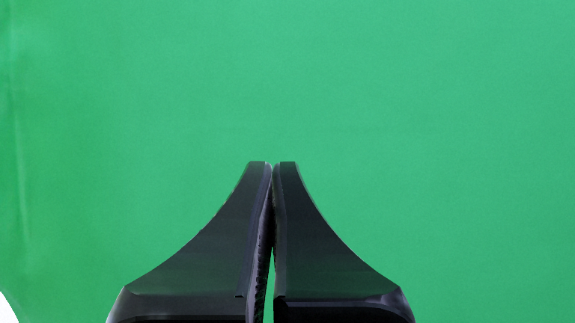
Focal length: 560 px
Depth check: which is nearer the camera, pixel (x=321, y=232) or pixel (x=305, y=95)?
pixel (x=321, y=232)
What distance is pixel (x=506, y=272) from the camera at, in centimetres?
53.6
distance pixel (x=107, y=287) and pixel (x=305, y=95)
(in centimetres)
26.5
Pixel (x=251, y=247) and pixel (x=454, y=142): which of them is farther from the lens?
pixel (x=454, y=142)
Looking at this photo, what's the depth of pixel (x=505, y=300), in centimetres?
53.6
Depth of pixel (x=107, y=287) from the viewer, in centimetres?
53.8
